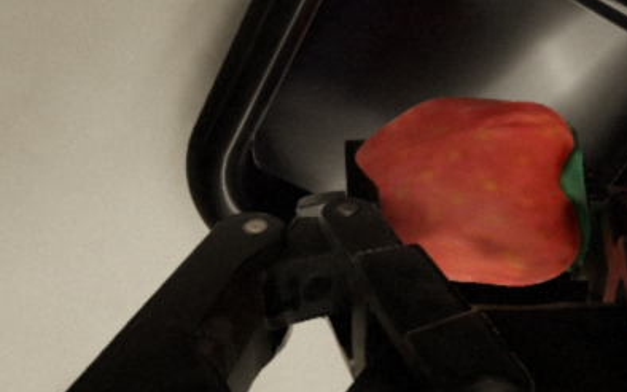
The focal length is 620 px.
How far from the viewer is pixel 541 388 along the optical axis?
3.38 inches

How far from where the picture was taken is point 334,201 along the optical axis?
13.0 cm

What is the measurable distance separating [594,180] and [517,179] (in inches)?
0.95

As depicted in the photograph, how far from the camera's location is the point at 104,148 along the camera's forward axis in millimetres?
215

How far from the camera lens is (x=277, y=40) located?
164 millimetres

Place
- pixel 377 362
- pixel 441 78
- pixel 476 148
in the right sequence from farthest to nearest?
pixel 441 78
pixel 476 148
pixel 377 362

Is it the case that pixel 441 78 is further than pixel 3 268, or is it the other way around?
pixel 3 268

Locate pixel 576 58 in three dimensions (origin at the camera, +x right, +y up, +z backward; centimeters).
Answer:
(8.4, 4.4, -19.2)

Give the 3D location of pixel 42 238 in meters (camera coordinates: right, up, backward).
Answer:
(-0.098, -0.015, -0.233)

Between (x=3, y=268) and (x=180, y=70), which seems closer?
(x=180, y=70)

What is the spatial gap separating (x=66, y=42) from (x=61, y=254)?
0.08 m

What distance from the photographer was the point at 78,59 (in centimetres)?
20.1

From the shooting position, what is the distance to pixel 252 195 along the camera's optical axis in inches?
7.73

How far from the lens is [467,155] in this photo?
12.9 centimetres

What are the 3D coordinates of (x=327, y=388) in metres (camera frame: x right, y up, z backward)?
(0.006, -0.077, -0.262)

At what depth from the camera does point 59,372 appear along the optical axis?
26.2cm

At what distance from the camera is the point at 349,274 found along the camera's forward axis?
4.41 inches

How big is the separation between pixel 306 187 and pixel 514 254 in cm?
10.1

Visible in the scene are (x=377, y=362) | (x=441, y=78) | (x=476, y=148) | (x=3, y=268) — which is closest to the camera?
(x=377, y=362)

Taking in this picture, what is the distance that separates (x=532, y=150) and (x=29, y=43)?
15.8cm

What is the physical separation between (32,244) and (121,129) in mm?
59

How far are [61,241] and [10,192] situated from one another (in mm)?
25

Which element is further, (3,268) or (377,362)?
(3,268)
